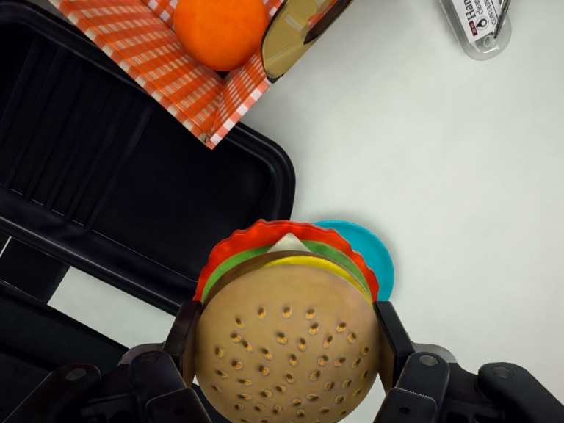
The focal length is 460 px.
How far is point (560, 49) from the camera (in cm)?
32.3
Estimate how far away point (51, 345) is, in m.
0.442
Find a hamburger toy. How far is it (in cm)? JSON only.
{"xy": [263, 346], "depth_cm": 14.6}
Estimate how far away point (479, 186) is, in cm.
35.2
